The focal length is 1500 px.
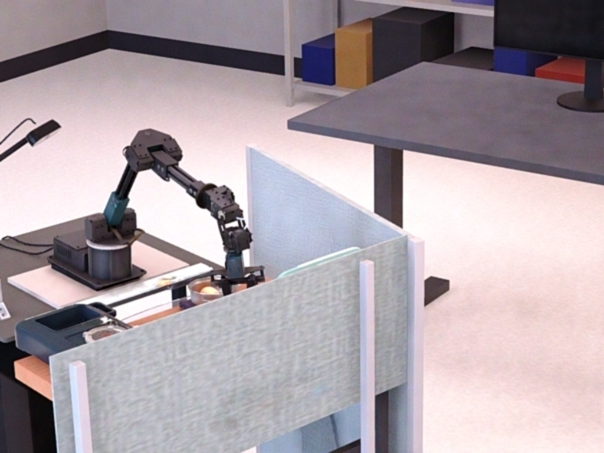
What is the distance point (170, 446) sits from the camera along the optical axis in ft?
8.196

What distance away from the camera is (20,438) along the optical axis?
3.174 m

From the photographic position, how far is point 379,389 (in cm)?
280.8

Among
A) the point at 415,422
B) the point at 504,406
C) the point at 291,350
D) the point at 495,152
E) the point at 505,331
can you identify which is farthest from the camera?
the point at 505,331

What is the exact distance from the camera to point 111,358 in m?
2.369

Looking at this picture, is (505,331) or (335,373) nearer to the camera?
(335,373)

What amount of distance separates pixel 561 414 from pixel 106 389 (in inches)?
76.91

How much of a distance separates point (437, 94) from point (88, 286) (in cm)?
161.1

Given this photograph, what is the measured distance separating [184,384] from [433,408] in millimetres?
1709

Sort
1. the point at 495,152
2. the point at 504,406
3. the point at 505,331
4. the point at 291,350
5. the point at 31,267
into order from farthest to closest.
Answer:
1. the point at 505,331
2. the point at 504,406
3. the point at 495,152
4. the point at 31,267
5. the point at 291,350

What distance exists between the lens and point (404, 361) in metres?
2.836

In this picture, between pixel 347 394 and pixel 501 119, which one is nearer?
pixel 347 394

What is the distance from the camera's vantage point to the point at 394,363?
2.818 metres

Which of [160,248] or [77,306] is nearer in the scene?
[77,306]

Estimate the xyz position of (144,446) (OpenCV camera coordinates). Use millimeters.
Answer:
(-259, 360, 2460)

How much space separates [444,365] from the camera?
14.205ft

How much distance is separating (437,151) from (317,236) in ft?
2.925

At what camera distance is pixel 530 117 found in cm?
411.0

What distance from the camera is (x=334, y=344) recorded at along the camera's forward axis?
2.696 meters

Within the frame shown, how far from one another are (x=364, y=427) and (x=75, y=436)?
2.109 ft

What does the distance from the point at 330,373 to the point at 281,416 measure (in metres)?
0.124

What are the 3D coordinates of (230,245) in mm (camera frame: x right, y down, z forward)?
(-126, 33, 2662)

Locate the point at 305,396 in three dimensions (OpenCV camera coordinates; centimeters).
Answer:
(0.6, 30.3, 268.1)
